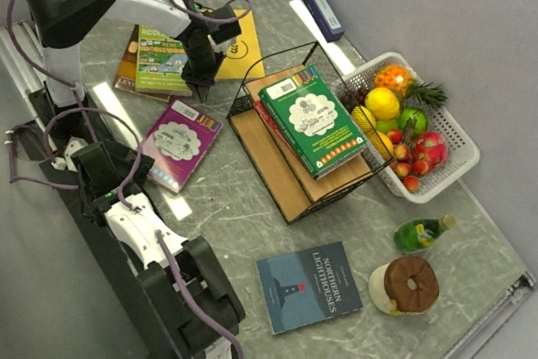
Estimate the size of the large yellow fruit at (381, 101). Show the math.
Real span ≈ 9.1 cm
Endpoints: (372, 90), (397, 118)
Apparent span = √((397 - 372)² + (118 - 90)²) = 38 px
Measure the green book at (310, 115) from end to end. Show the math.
Real span ≈ 19.6 cm
Endpoints: (285, 77), (340, 159)
Apparent span = √((340 - 285)² + (159 - 77)²) = 99 px
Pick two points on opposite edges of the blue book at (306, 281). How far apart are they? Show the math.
Real span ≈ 14.7 cm
Endpoints: (299, 250), (317, 321)
Apparent span = √((317 - 299)² + (321 - 250)²) = 73 px
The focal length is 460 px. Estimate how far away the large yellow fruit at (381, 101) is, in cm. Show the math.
Depth = focal length × real span / apparent span = 460 × 9.1 / 38 = 110.2 cm
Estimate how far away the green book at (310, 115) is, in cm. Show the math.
Depth = focal length × real span / apparent span = 460 × 19.6 / 99 = 91.1 cm
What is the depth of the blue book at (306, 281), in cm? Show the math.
Depth = focal length × real span / apparent span = 460 × 14.7 / 73 = 92.6 cm
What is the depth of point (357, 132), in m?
0.915
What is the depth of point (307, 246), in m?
1.034
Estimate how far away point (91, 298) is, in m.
0.884
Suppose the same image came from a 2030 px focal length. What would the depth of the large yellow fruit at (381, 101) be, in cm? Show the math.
Depth = focal length × real span / apparent span = 2030 × 9.1 / 38 = 486.1 cm
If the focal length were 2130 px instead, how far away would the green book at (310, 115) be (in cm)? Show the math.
Depth = focal length × real span / apparent span = 2130 × 19.6 / 99 = 421.7 cm
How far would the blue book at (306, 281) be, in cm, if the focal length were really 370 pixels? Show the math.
Depth = focal length × real span / apparent span = 370 × 14.7 / 73 = 74.5 cm
